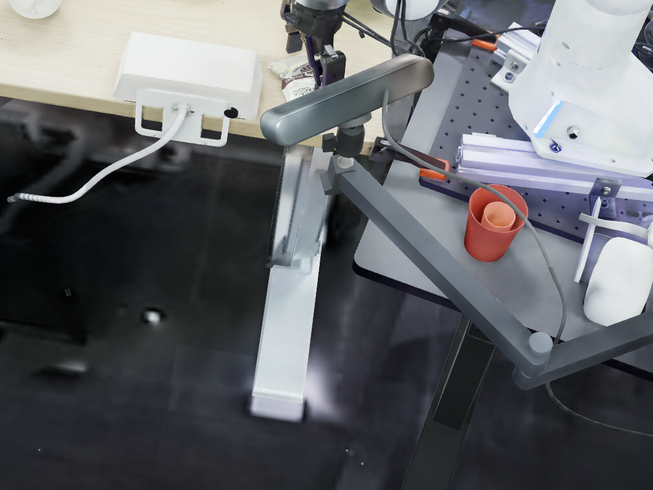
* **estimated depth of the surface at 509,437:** 8.5 feet
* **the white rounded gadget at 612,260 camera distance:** 5.9 feet
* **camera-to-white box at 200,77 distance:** 6.2 feet
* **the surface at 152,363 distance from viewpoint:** 8.4 feet
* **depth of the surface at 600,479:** 8.4 feet
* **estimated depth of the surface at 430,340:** 8.8 feet
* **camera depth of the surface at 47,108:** 9.4 feet
